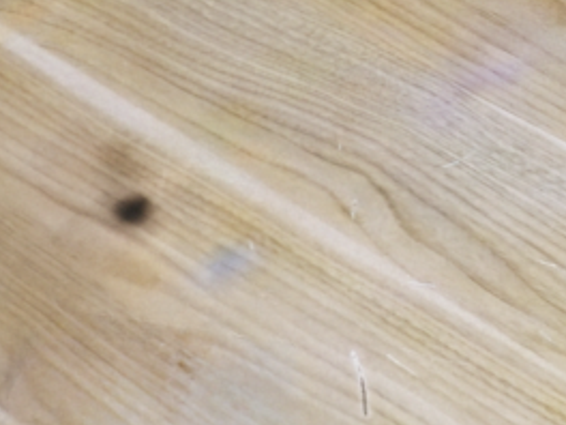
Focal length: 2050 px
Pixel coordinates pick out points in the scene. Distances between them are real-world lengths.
the spot at pixel column 348, row 372 → the spot at pixel column 65, row 288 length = 0.16 m.
nearer the camera, the spot at pixel column 348, row 372 or the spot at pixel column 20, row 147 = The spot at pixel column 348, row 372.
the spot at pixel column 20, row 147 to the spot at pixel column 176, row 181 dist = 0.10 m.
the spot at pixel column 123, row 110 distance from viewpoint = 1.10 m.
the spot at pixel column 363, row 89 distance from lens = 1.07 m.
distance camera to the spot at pixel column 176, row 181 = 1.05 m.
estimated depth of the spot at pixel column 20, row 277 = 1.03 m.
camera-to-spot at pixel column 65, row 288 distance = 1.02 m.
